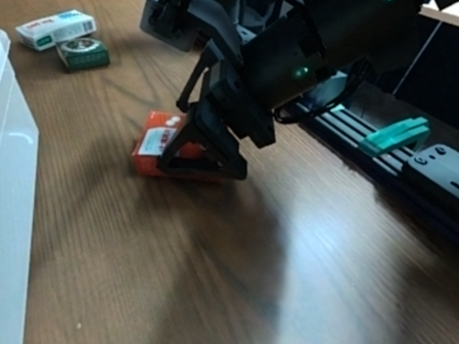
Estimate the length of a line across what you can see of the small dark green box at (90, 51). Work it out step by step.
True span ≈ 7.3 cm
Endpoints: (60, 57), (108, 49)
Span in the image = √((108 − 60)² + (57 − 49)²) = 49 px
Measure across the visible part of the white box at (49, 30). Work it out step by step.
True span ≈ 12.9 cm
Endpoints: (20, 41), (91, 17)
Span in the image = √((91 − 20)² + (41 − 17)²) = 75 px
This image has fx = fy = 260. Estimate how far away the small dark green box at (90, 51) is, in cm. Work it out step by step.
Distance from the camera = focal length × true span / span in the image = 260 × 7.3 / 49 = 38.7 cm
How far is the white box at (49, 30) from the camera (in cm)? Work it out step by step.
Distance from the camera = focal length × true span / span in the image = 260 × 12.9 / 75 = 44.7 cm
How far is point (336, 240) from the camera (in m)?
0.226
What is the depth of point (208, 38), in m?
0.503
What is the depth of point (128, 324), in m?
0.169
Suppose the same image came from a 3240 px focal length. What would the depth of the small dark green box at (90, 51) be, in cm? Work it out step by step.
Distance from the camera = focal length × true span / span in the image = 3240 × 7.3 / 49 = 482.7 cm
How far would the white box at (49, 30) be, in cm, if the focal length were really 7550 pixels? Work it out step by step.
Distance from the camera = focal length × true span / span in the image = 7550 × 12.9 / 75 = 1298.6 cm
